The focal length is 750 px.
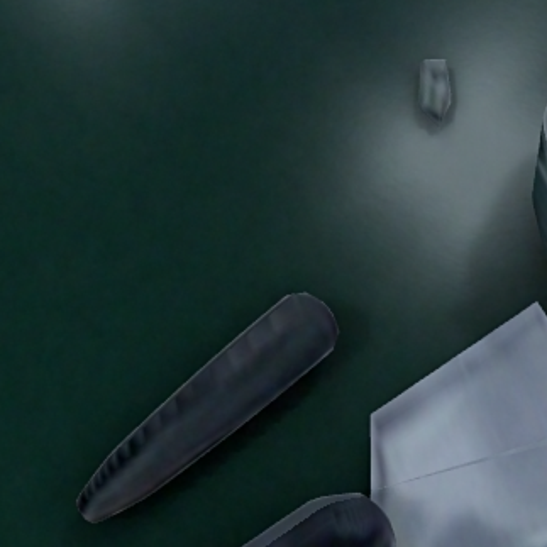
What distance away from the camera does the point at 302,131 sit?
31.2 cm

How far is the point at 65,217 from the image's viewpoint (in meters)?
0.280

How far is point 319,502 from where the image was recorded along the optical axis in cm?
21.4

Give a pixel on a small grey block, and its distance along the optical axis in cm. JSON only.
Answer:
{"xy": [430, 82], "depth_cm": 32.1}

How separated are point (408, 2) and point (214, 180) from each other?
0.452 feet

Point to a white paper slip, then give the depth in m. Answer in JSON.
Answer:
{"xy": [503, 420], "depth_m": 0.253}

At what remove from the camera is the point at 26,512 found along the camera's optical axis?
0.225m

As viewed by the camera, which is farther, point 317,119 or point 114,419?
point 317,119

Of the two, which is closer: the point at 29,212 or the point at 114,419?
the point at 114,419

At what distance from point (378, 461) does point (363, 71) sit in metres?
0.173

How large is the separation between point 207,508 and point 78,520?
4.0 cm

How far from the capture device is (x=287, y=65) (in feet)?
1.081

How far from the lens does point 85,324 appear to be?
0.259 metres

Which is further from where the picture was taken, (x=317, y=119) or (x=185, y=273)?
(x=317, y=119)

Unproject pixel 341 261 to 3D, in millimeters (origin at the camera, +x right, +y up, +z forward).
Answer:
(25, 4, 282)

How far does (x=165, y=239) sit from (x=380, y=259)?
8.1 centimetres

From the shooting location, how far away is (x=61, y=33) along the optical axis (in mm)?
327

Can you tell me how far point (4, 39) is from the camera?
0.322m

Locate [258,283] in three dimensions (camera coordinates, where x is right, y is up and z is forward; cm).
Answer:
(-0.6, -0.4, 27.4)
